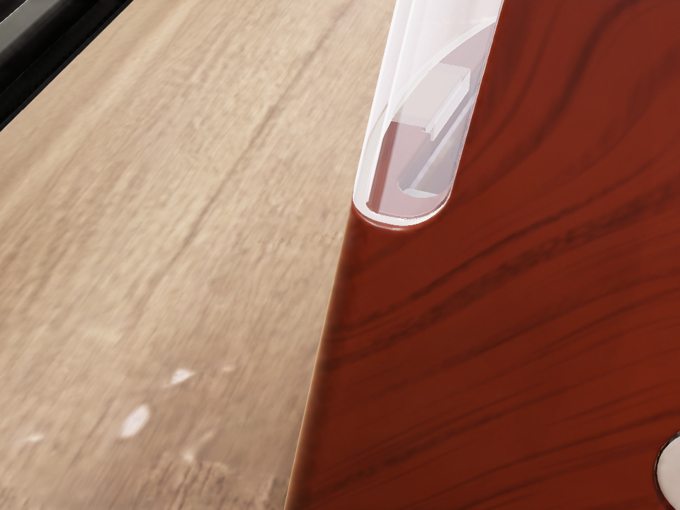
<question>Does the spot at (235, 193) appear closer to the camera than the spot at (329, 439) in this picture? (yes/no)</question>
<answer>no</answer>
<question>How far from the camera would you say the spot at (556, 279) is?</question>
<answer>Relative to the camera, the spot at (556, 279) sits at a depth of 19.5 centimetres.</answer>
<question>Please compare the spot at (360, 34) and the spot at (482, 110) and say which is nearer to the camera.</question>
<answer>Of the spot at (360, 34) and the spot at (482, 110), the lower depth value goes to the spot at (482, 110).</answer>
